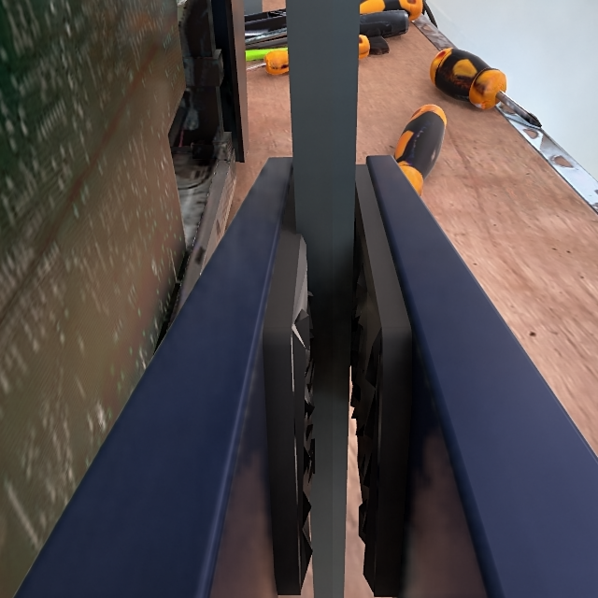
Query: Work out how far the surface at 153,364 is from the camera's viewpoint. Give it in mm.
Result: The surface at 153,364 is at a depth of 37 mm.
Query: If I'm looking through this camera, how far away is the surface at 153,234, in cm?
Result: From the viewpoint of this photo, the surface at 153,234 is 23 cm away.
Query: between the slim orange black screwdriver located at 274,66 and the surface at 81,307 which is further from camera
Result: Between the slim orange black screwdriver located at 274,66 and the surface at 81,307, the object deeper in the scene is the slim orange black screwdriver located at 274,66.
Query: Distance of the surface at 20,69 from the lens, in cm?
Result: In this image, the depth of the surface at 20,69 is roughly 13 cm.
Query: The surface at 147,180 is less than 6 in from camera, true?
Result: no
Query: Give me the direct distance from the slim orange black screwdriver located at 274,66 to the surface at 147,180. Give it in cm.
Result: The straight-line distance between the slim orange black screwdriver located at 274,66 and the surface at 147,180 is 31 cm.
